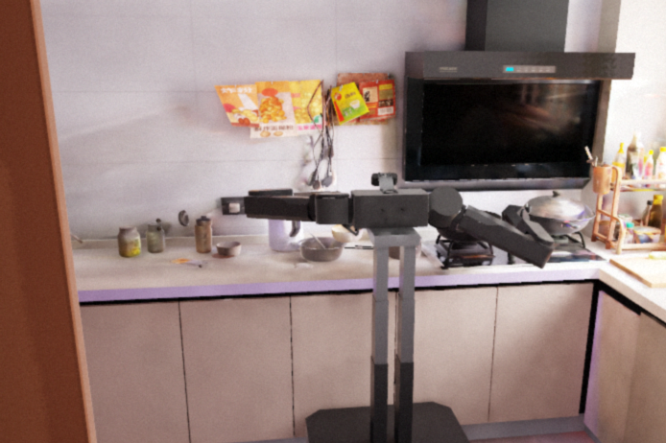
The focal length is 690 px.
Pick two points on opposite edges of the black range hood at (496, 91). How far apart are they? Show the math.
Physical size ≈ 91.0 cm
Opposite edges: (404, 91), (599, 91)
Apparent size = 599 - 404 = 195 px
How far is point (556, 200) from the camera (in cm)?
302.5
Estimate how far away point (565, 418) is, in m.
3.153
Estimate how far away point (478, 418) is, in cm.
300.2
